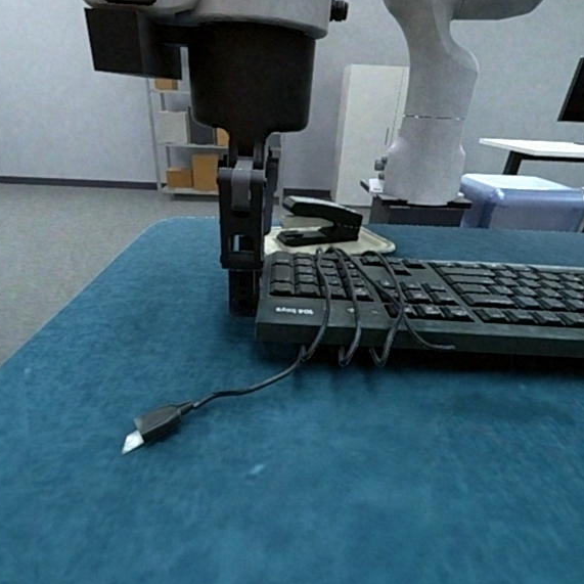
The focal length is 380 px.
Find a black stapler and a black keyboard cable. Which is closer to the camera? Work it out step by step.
Black stapler: pixel (325, 218), depth ≈ 46.9 cm
Black keyboard cable: pixel (164, 418), depth ≈ 20.2 cm
Depths: 20.2 < 46.9
Closer: black keyboard cable
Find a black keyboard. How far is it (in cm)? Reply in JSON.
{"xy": [322, 308], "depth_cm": 26.1}
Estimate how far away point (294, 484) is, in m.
0.18
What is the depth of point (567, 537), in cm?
16.7
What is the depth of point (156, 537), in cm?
16.0
